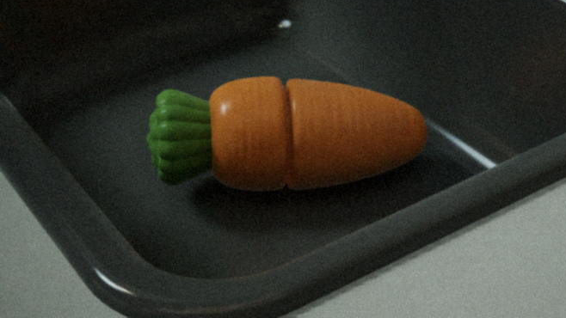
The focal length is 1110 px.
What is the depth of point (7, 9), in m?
0.414
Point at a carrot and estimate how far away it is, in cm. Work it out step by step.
Location: (337, 148)
Opposite edges: (355, 86), (357, 180)
Size in the image = √((357 − 355)² + (180 − 86)²) = 94 px
Real size ≈ 3.0 cm
Depth = focal length × real size / size in the image = 1110 × 3.0 / 94 = 35.4 cm
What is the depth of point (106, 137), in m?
0.401
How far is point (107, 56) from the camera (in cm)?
43.8
